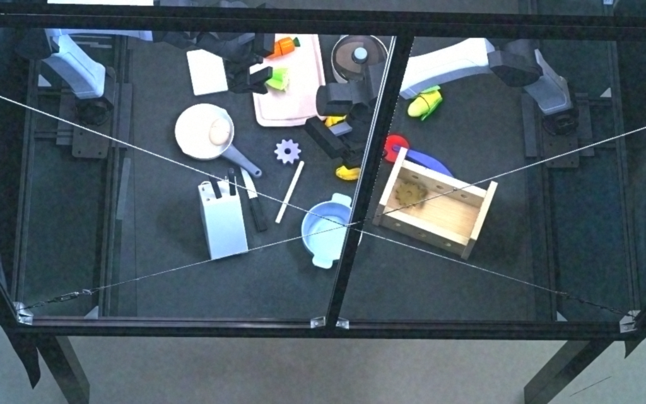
What depth would a depth sensor at the camera report for the white frying pan at pixel (193, 129) in meters? Number only.
2.78
Next, the distance between the white frying pan at pixel (193, 129) and the white board at pixel (213, 79). I need it in meters. Number only.
0.12
Between the starfruit at pixel (282, 82) and the purple toy gear at pixel (294, 147), how far is it in meters? Number only.
0.14
